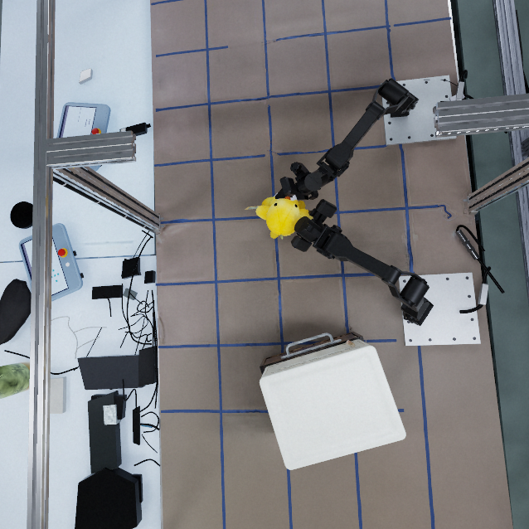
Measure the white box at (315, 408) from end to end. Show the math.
Actual size ≈ 32.7 cm
Endpoints: (272, 422), (388, 385)
Apparent size = √((388 - 272)² + (422 - 385)²) = 122 px
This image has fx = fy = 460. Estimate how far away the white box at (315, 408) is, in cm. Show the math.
Distance from the camera = focal length × actual size / apparent size = 460 × 32.7 / 122 = 123.3 cm
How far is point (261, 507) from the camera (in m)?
1.65
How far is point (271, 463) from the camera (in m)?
1.66
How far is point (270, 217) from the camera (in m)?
1.49
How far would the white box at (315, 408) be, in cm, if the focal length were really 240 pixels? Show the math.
Distance from the camera = focal length × actual size / apparent size = 240 × 32.7 / 122 = 64.3 cm
